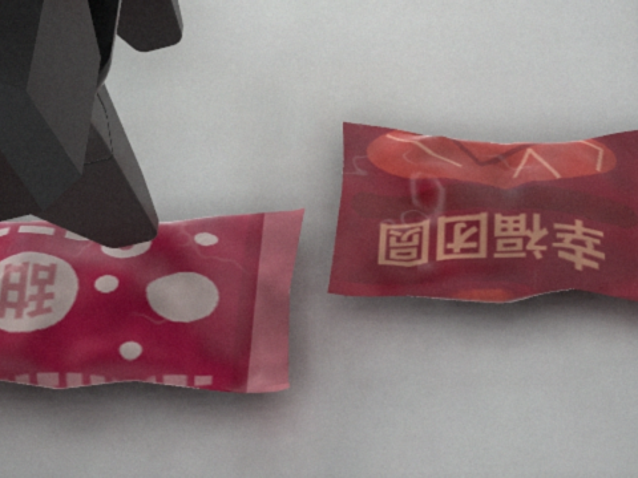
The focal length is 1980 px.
The range from the camera to the dark red packet near (x=443, y=234) is 41.8 centimetres.
Along the camera's viewing axis, pixel (x=180, y=299) is 40.8 centimetres out.
Measured point to point, pixel (x=336, y=428) and the dark red packet near (x=443, y=234) are 4.8 centimetres apart.
Of pixel (x=336, y=428) and pixel (x=114, y=65), the more remote from the camera is pixel (x=114, y=65).
